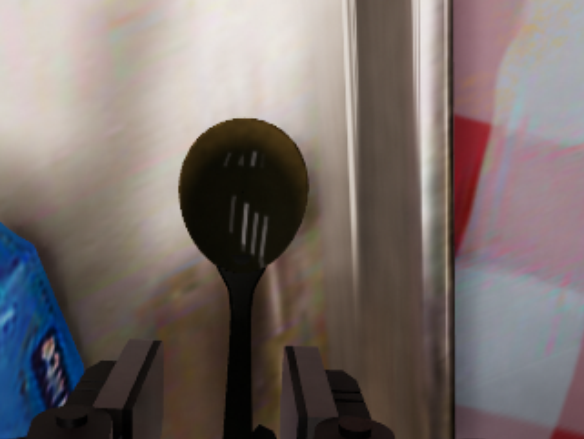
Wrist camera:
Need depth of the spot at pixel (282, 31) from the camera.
21.1 cm.
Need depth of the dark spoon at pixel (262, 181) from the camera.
21.2 cm.
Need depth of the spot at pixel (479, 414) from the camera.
23.6 cm.
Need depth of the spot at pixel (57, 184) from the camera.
21.4 cm.
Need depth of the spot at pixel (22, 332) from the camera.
20.5 cm.
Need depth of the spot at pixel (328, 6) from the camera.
21.0 cm.
